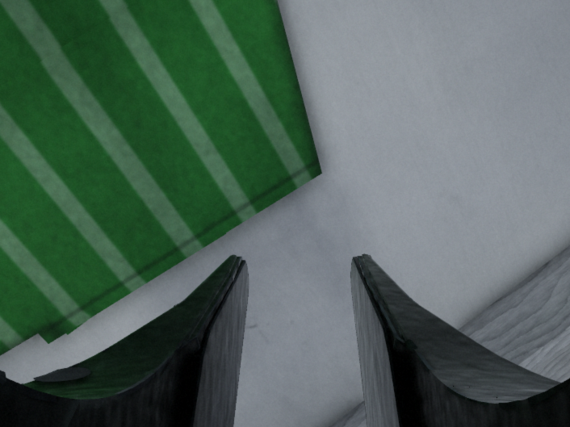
Prompt: Is it the case that the surface at column 74, row 112 is closer to the camera than the surface at column 77, row 381? Return a boolean.
Response: false

Prompt: Is it the case that the surface at column 276, row 269 is closer to the camera than the surface at column 439, row 348? Return a boolean.
Response: false

Prompt: Is it the case that the surface at column 166, row 399 is closer to the camera than the surface at column 307, row 233? Return a boolean.
Response: true

